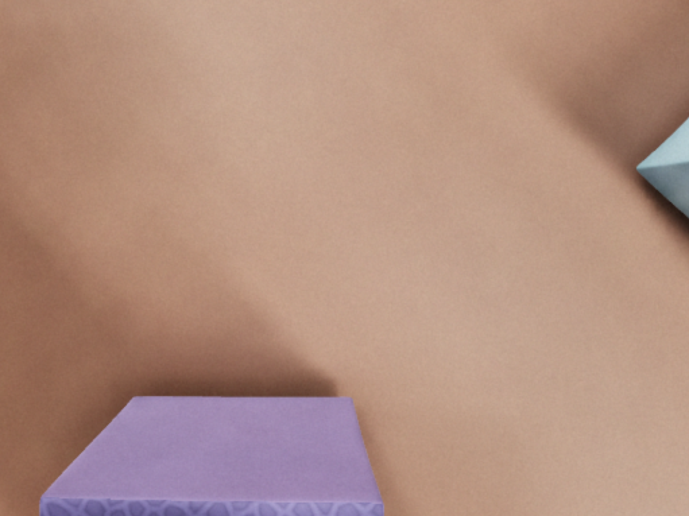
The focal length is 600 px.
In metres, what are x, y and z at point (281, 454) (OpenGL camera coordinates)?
(-0.014, -0.040, -0.126)

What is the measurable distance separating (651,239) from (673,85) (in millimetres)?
44

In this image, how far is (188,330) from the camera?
0.168 m

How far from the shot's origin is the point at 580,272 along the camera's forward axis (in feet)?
0.583

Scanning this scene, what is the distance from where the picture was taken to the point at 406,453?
0.579 feet

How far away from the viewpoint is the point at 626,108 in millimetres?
176

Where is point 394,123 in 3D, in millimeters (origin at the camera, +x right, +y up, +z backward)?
(13, 38, -169)

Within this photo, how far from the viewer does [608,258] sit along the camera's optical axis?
0.585 ft

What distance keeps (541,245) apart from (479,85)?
48 mm

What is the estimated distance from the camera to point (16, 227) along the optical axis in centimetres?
16.1

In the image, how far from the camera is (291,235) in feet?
0.554

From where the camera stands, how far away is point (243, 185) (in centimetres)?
16.6

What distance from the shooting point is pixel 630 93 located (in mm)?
176

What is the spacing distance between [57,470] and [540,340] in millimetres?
141

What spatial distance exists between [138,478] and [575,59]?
0.506 feet

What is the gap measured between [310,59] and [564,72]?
0.071 m

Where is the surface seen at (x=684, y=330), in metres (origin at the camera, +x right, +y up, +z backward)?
(0.094, -0.019, -0.182)

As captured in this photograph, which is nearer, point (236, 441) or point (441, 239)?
point (236, 441)

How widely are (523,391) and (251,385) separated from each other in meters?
0.077
